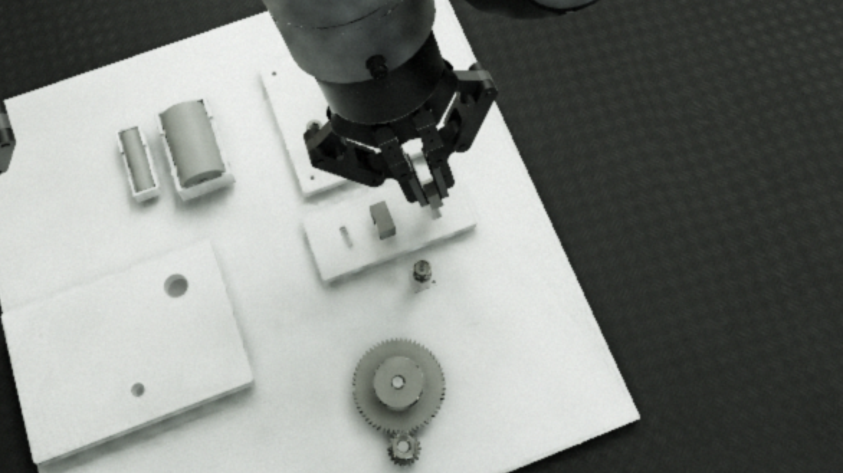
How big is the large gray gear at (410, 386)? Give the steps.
True size ≈ 6.2 cm
Edges: (352, 386), (445, 386)
Size in pixels = 445 - 352 = 93 px
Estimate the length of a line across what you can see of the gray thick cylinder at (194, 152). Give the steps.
True size ≈ 5.9 cm
Edges: (178, 103), (204, 179)
Size in pixels = √((204 - 178)² + (179 - 103)²) = 80 px
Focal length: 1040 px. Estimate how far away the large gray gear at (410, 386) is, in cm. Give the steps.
Distance = focal length · true size / size in pixels = 1040 · 6.2 / 93 = 69.3 cm
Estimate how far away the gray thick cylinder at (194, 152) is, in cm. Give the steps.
Distance = focal length · true size / size in pixels = 1040 · 5.9 / 80 = 76.7 cm
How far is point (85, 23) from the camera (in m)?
0.828
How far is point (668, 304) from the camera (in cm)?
72.6
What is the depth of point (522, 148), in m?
0.775
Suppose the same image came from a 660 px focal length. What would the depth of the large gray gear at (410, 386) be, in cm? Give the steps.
Distance = focal length · true size / size in pixels = 660 · 6.2 / 93 = 44.0 cm
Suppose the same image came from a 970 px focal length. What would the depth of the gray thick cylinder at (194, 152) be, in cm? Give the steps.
Distance = focal length · true size / size in pixels = 970 · 5.9 / 80 = 71.5 cm
